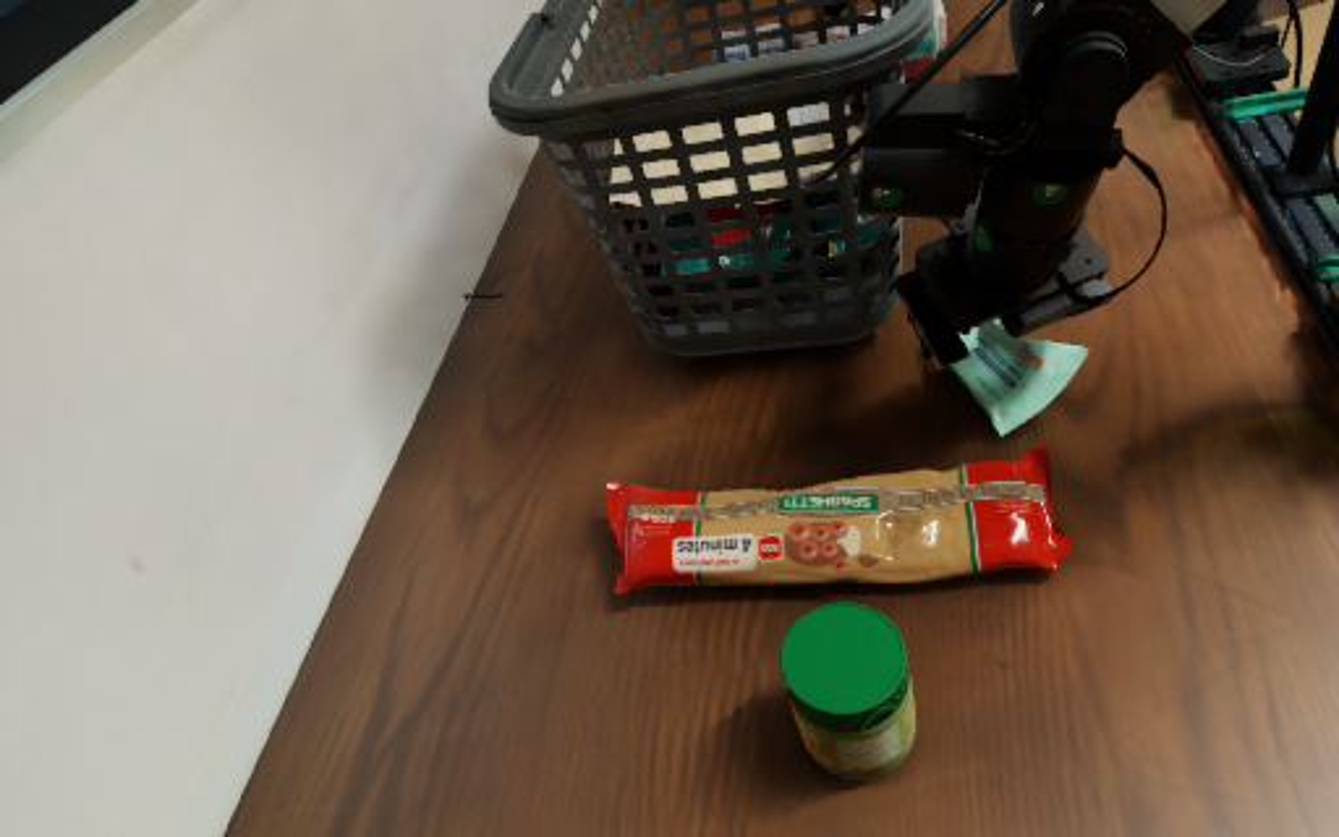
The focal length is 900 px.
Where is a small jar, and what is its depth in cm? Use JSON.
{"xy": [887, 741], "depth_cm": 47.4}
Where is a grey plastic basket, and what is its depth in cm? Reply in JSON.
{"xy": [694, 299], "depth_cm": 71.4}
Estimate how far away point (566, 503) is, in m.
0.714
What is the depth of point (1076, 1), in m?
0.399
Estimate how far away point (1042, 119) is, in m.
0.430
